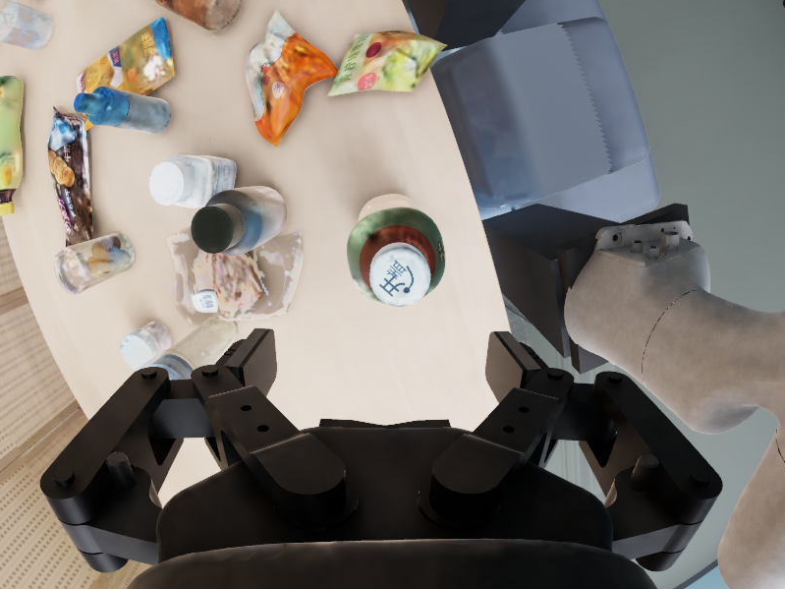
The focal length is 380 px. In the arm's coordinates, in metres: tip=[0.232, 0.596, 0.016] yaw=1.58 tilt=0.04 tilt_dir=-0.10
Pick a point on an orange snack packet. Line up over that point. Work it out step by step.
Orange snack packet: at (282, 70)
Going straight down, the gripper lands at: (381, 292)
Gap right in the image ≈ -0.104 m
Gap up in the image ≈ 0.177 m
Image right, in the arm's axes = (cos(yaw), sin(yaw)) = (cos(1.58), sin(1.58)) = (-0.009, 1.000)
Image up, in the arm's axes = (-sin(yaw), cos(yaw)) = (-1.000, -0.009)
Move = gap right × image right + gap up × image up = -0.104 × (-0.009, 1.000) + 0.177 × (-1.000, -0.009) = (-0.176, -0.106) m
Goal = tip + move = (0.232, 0.596) + (-0.176, -0.106) = (0.056, 0.490) m
Distance to move = √((-0.176)² + (-0.106)²) = 0.205 m
Lined up already (within 0.02 m)? 0.205 ≥ 0.02, so no
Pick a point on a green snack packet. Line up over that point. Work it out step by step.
Green snack packet: at (404, 58)
Going straight down, the gripper lands at: (381, 292)
Gap right in the image ≈ 0.020 m
Gap up in the image ≈ 0.188 m
Image right, in the arm's axes = (cos(yaw), sin(yaw)) = (cos(1.58), sin(1.58)) = (-0.009, 1.000)
Image up, in the arm's axes = (-sin(yaw), cos(yaw)) = (-1.000, -0.009)
Move = gap right × image right + gap up × image up = 0.020 × (-0.009, 1.000) + 0.188 × (-1.000, -0.009) = (-0.188, 0.018) m
Goal = tip + move = (0.232, 0.596) + (-0.188, 0.018) = (0.044, 0.614) m
Distance to move = √((-0.188)² + 0.018²) = 0.189 m
Lined up already (within 0.02 m)? 0.189 ≥ 0.02, so no
